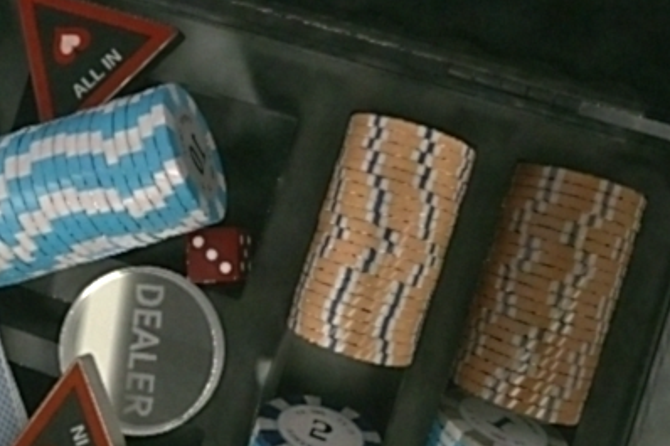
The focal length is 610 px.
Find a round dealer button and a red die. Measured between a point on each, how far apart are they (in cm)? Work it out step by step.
Round dealer button: pixel (147, 308), depth ≈ 18.2 cm
Red die: pixel (234, 248), depth ≈ 18.0 cm
Gap in the image plane ≈ 3.2 cm
Depth gap = 18.2 − 18.0 = 0.2 cm
Straight-line distance = √(gap in the image plane² + depth gap²) = √(3.2² + 0.2²) = 3.2 cm
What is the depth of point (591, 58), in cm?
16.7
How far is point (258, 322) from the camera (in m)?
0.18
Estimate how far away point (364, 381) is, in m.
0.20
